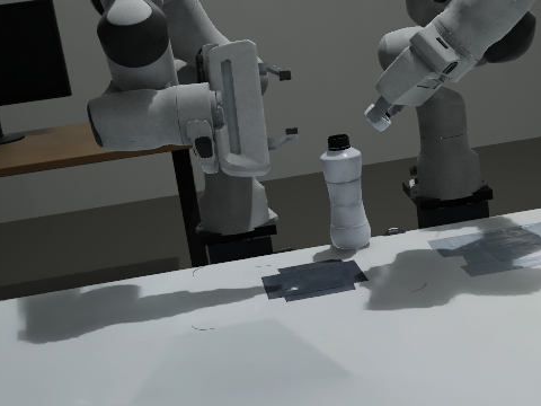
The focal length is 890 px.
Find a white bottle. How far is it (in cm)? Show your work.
Position in the image: (343, 223)
Edge pixels: (337, 134), (352, 248)
Span in the image = sqrt((352 - 337)^2 + (248 - 134)^2) = 115 px
Real span: about 18.4 cm
Distance from the camera = focal length * real span / span in the image = 890 * 18.4 / 115 = 142.4 cm
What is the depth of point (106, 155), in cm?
277.9
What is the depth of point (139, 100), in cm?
127.3
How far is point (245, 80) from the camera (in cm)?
131.1
